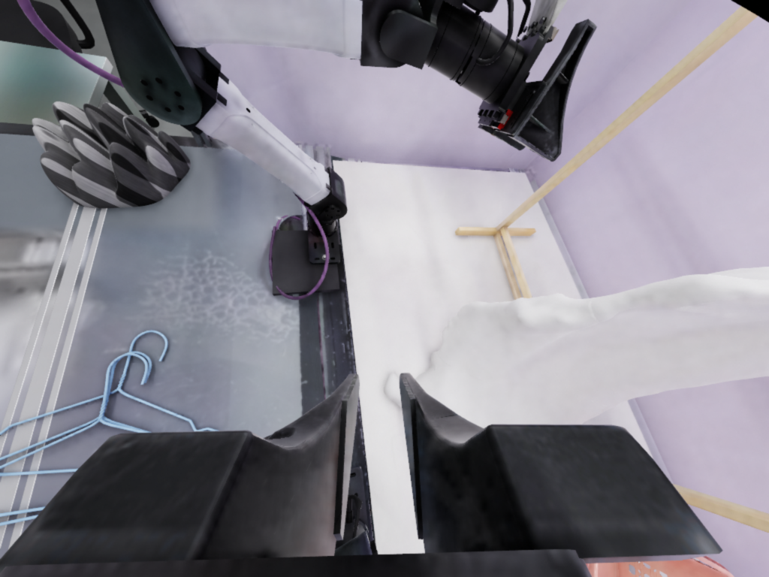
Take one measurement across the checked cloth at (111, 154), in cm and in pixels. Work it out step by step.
Physical size ~ 21.9 cm
Edges: (110, 208), (112, 104)
Size in the image = sqrt((112 - 110)**2 + (208 - 104)**2) = 104 px
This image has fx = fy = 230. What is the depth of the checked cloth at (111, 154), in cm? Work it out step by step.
Depth = focal length * physical size / size in the image = 230 * 21.9 / 104 = 48.4 cm
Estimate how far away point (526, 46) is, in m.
0.264
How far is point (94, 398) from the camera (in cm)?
38.7
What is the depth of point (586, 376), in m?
0.415
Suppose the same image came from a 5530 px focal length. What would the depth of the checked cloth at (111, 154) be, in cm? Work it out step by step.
Depth = focal length * physical size / size in the image = 5530 * 21.9 / 104 = 1164.5 cm
